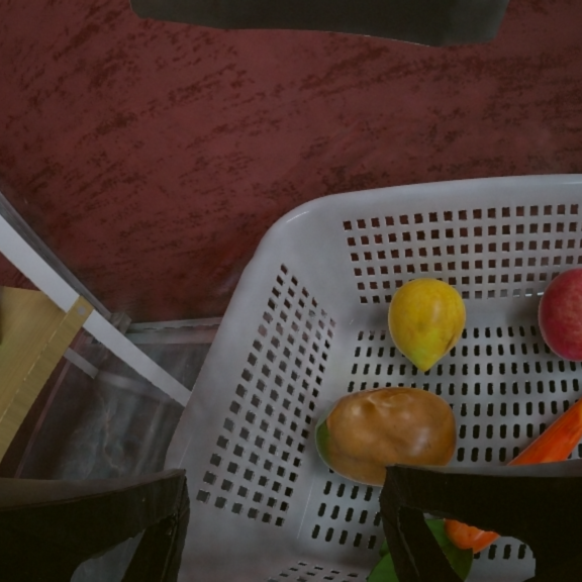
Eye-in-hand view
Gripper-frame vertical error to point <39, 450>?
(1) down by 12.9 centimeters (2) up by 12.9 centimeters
1
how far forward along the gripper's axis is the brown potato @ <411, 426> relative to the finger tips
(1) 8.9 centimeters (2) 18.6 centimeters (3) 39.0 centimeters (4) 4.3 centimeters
1
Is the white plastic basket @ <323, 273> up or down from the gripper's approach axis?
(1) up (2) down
1
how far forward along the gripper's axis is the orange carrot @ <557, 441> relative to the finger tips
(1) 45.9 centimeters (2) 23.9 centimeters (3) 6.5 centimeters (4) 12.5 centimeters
3
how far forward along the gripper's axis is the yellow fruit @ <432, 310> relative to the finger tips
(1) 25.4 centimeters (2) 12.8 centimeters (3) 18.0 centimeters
2
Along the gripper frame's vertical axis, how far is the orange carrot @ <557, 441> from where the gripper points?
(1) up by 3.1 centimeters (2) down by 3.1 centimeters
2
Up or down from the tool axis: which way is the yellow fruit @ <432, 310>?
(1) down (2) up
2
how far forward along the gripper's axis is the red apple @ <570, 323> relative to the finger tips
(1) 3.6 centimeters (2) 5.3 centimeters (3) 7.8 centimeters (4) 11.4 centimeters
3
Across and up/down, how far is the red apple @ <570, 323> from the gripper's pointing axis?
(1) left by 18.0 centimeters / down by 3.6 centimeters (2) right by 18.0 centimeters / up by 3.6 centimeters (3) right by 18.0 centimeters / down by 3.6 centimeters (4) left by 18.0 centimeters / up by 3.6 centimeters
2
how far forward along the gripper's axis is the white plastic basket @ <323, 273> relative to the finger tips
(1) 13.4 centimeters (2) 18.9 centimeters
2
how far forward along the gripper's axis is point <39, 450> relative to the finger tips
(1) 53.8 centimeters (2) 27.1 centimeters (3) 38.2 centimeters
2
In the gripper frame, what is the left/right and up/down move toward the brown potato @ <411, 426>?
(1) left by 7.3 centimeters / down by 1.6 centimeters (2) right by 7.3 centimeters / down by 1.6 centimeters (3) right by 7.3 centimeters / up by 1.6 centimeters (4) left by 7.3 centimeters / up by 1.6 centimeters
2
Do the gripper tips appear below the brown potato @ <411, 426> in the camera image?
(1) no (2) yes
2
